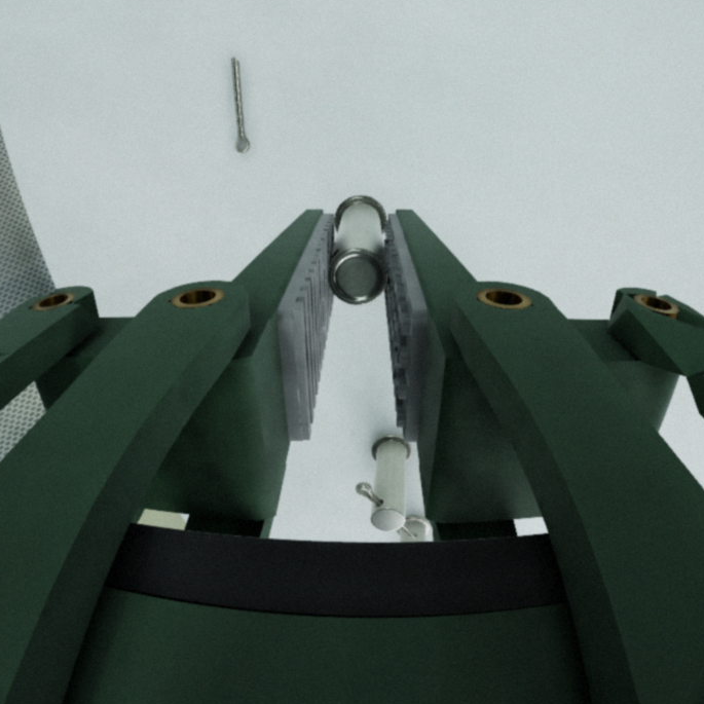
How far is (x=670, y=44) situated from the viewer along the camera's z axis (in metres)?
0.166

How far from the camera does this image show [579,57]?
18.1cm

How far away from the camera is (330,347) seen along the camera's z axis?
0.271m

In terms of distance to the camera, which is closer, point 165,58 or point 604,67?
point 604,67

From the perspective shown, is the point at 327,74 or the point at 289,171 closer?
the point at 327,74

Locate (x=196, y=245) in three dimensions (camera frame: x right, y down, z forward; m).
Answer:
(-0.091, -0.062, 0.250)

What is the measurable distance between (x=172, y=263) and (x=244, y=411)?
23.8 cm

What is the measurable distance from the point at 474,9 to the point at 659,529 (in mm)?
246

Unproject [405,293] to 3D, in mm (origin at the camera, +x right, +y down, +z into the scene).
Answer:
(8, -9, 67)

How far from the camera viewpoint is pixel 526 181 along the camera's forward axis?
21.5cm

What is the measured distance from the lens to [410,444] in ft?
0.965

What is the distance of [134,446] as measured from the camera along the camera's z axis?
0.084 feet

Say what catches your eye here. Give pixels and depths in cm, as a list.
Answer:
- silver metal pin [363, 279]: 10.0 cm

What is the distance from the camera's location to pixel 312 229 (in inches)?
3.77

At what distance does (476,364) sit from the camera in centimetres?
3.9

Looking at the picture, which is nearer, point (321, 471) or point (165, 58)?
point (165, 58)

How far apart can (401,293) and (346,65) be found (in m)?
0.189

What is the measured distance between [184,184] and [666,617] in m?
0.267
